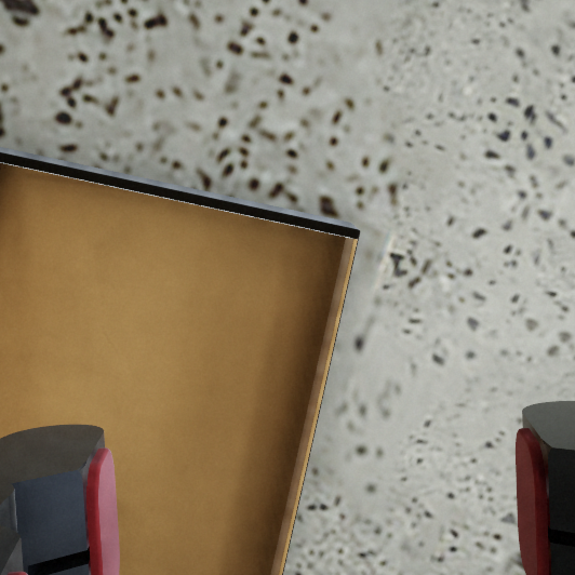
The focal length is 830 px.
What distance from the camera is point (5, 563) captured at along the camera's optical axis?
4.88 inches

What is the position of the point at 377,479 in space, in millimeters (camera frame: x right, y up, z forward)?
(37, -78, 336)

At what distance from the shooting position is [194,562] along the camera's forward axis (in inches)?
13.36

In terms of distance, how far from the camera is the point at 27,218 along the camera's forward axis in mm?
322

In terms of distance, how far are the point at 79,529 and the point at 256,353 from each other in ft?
0.520

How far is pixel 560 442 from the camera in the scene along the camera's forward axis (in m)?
0.175

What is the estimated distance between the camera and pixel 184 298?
325mm

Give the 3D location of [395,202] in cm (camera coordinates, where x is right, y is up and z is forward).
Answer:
(4.2, 3.3, 32.1)

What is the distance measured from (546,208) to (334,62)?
0.326ft

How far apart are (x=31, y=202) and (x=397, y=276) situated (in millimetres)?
144

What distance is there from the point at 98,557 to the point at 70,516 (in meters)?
0.012

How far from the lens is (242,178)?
0.321 meters

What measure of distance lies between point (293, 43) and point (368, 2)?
0.104 ft

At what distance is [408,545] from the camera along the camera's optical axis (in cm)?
34.0

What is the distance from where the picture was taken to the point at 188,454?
0.333 m

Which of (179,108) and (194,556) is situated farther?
(194,556)

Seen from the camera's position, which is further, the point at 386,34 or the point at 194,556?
the point at 194,556

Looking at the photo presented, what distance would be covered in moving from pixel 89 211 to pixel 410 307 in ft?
0.428

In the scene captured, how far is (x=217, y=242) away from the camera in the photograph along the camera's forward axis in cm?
32.2

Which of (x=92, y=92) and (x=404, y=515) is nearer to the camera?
(x=92, y=92)

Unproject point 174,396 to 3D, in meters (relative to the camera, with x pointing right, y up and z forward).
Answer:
(-0.045, -0.043, 0.330)
